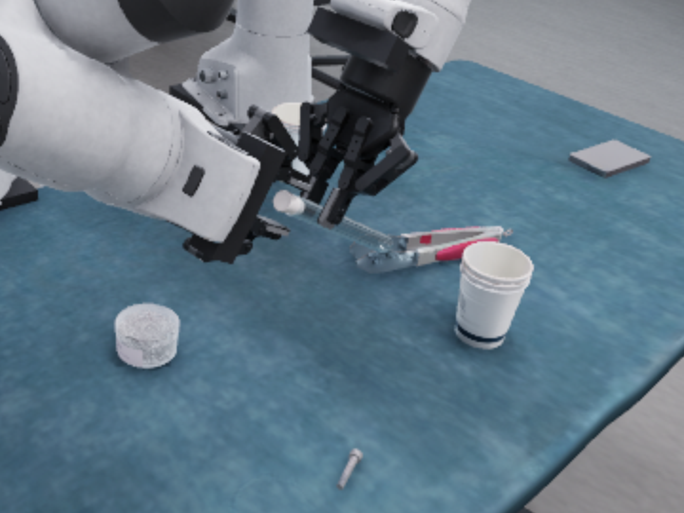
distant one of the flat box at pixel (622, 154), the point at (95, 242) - The flat box at pixel (622, 154)
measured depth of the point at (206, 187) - 60.8 cm
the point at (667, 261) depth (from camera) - 118.2 cm
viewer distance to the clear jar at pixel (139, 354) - 86.4 cm
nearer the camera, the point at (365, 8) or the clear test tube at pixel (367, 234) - The point at (365, 8)
